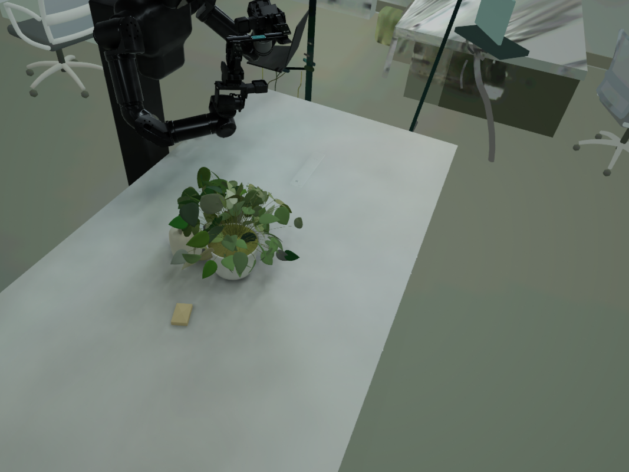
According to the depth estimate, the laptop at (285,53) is 2.8 m from the camera.
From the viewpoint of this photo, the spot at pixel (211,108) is 1.8 m away.
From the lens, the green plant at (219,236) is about 1.6 m away.
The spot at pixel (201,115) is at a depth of 1.7 m.
